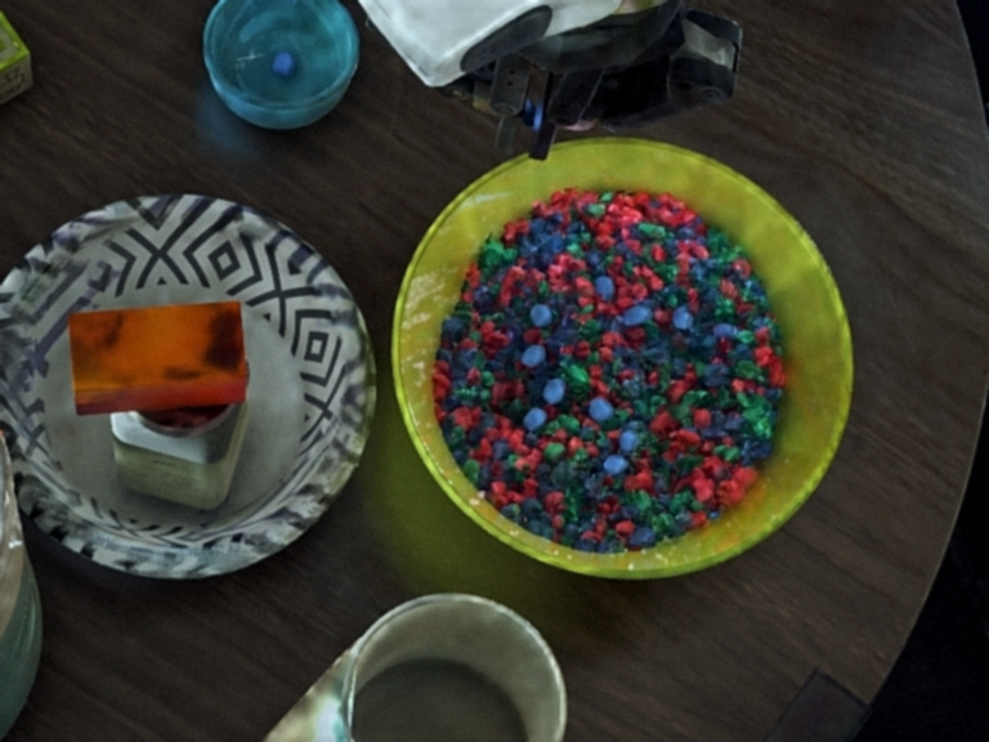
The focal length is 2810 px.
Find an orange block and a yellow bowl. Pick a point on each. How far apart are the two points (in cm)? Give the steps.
Orange block: pixel (187, 357), depth ≈ 96.2 cm
Yellow bowl: pixel (813, 358), depth ≈ 108.4 cm
Gap in the image plane ≈ 22.8 cm
Depth gap = 108.4 − 96.2 = 12.2 cm
Straight-line distance = √(gap in the image plane² + depth gap²) = √(22.8² + 12.2²) = 25.9 cm
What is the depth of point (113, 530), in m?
1.052
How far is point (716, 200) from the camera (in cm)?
109.6
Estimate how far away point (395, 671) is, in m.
1.068
